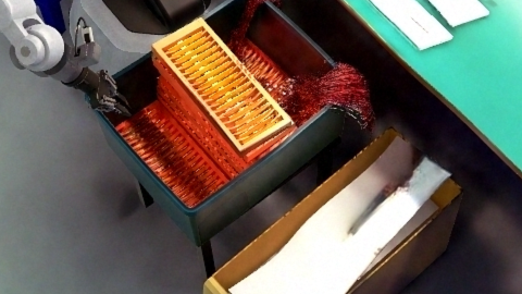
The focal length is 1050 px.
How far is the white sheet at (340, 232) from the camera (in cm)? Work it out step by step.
Physical size ≈ 19.4 cm
Endpoints: (319, 209), (369, 264)
Size in the image = √((369 − 319)² + (264 − 209)²) = 74 px
Depth = focal length × physical size / size in the image = 1050 × 19.4 / 74 = 275.3 cm
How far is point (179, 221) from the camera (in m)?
2.567
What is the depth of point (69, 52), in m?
2.156
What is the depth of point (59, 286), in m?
2.954
